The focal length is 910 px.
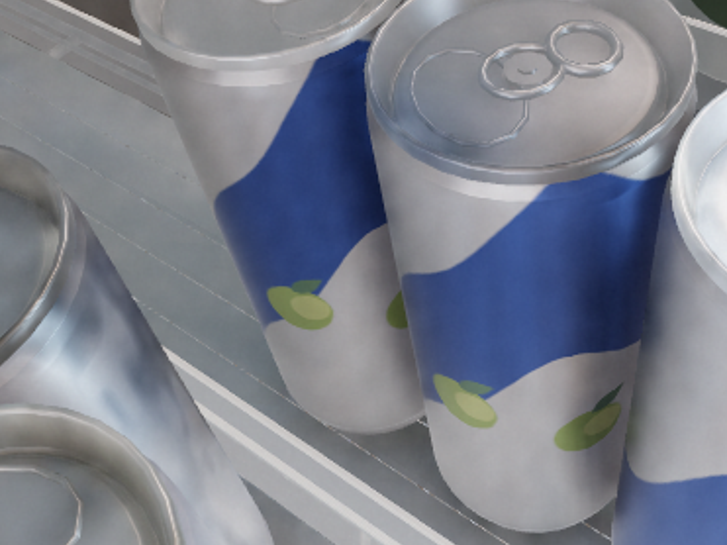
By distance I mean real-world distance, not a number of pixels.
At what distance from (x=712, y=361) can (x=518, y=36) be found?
0.063 m

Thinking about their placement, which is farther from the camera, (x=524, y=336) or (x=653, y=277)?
(x=524, y=336)

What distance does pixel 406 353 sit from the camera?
0.223 m

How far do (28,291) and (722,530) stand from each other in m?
0.116

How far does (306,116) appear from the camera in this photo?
6.28 inches

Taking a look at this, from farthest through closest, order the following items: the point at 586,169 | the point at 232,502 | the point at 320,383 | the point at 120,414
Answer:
the point at 320,383
the point at 232,502
the point at 120,414
the point at 586,169

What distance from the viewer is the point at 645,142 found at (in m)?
0.126

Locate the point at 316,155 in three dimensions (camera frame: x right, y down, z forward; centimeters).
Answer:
(-0.8, -2.1, 16.7)

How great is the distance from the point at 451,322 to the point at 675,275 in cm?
4.9

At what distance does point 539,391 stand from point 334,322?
0.184 feet

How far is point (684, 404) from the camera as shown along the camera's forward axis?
0.134 m

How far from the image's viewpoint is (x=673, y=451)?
14.6 centimetres

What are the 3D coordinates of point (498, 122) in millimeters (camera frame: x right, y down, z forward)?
(21, -23, 138)

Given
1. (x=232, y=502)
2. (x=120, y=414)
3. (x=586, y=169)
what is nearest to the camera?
(x=586, y=169)

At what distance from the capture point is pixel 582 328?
0.154m

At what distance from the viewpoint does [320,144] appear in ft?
0.541

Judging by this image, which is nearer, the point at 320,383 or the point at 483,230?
the point at 483,230

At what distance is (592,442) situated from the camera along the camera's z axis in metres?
0.189

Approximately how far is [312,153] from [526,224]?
0.049 metres

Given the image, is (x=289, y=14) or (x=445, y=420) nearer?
(x=289, y=14)

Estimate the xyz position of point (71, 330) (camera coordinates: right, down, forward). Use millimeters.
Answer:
(-41, 8, 130)

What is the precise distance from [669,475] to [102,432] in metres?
0.094

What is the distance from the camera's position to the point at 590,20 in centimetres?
14.6
